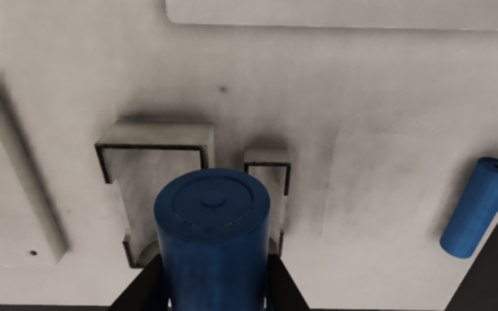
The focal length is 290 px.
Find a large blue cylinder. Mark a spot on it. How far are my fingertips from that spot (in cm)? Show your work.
Where the fingertips would meet: pixel (213, 263), depth ≈ 10.1 cm
Large blue cylinder: pixel (208, 250), depth ≈ 6.9 cm
Ahead = object depth - fingertip depth = 6.9 - 10.1 = -3.2 cm
Right of the fingertips ≈ 0.3 cm
Down from the fingertips ≈ -1.5 cm
Straight-line distance = √(ahead² + right² + down²) = √((-3.2)² + 0.3² + (-1.5)²) = 3.5 cm
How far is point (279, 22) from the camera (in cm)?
8.9
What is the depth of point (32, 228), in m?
0.139
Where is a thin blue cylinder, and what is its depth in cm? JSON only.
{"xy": [470, 214], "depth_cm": 13.0}
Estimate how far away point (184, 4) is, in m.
0.086
